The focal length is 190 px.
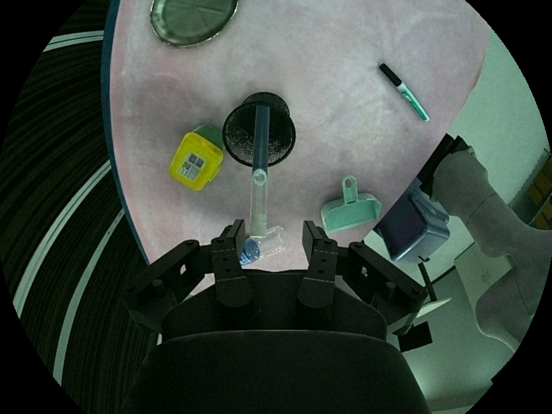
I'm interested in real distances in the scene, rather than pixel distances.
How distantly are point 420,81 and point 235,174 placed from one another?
0.400 m

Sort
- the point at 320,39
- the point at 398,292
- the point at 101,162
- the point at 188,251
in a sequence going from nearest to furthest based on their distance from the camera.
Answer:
the point at 398,292 → the point at 188,251 → the point at 320,39 → the point at 101,162

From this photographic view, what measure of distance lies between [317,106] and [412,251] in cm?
58.4

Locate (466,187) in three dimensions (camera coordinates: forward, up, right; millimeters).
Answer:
(258, 41, 393)

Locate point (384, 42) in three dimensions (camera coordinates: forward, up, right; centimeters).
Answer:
(18.9, 25.6, 17.0)

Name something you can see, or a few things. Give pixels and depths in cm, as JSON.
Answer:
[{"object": "yellow lidded box", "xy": [204, 129], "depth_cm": 27.2}, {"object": "black pen holder", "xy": [284, 127], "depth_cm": 30.1}, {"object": "test tube", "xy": [262, 116], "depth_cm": 24.4}, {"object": "green dustpan", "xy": [358, 214], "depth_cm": 44.9}]

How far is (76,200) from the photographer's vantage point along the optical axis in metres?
0.411

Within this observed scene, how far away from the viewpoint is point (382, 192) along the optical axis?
1.318 feet

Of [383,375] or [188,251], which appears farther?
[188,251]

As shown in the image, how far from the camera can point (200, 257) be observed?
10.4 cm

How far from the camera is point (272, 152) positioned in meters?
0.269

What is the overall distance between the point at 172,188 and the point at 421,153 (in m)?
0.559

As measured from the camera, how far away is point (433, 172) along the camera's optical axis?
1.142 ft

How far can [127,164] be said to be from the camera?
0.330 m

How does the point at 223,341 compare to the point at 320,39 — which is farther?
the point at 320,39

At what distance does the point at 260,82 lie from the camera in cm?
25.1

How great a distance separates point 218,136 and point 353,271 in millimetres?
276

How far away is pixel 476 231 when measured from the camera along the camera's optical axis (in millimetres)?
228
